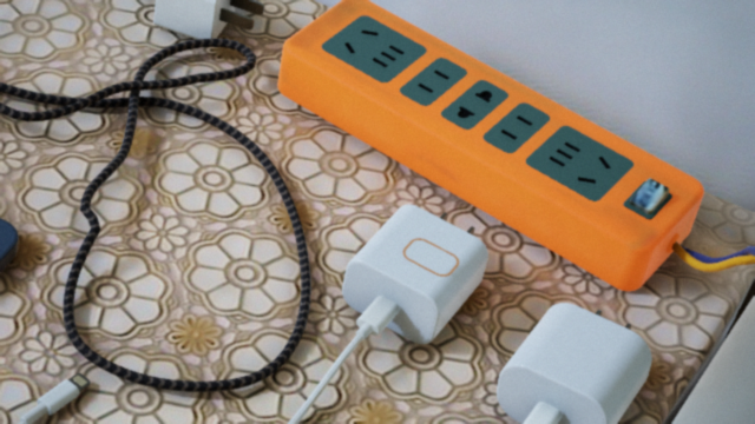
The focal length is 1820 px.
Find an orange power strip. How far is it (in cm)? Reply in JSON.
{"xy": [622, 189], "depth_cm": 75.2}
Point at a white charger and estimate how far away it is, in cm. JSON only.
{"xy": [401, 289], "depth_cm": 69.5}
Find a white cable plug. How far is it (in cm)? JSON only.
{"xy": [63, 393], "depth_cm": 65.6}
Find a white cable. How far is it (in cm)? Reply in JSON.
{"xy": [342, 355], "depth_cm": 68.0}
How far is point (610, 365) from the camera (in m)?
0.67
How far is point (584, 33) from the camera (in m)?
0.82
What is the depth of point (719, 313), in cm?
74.2
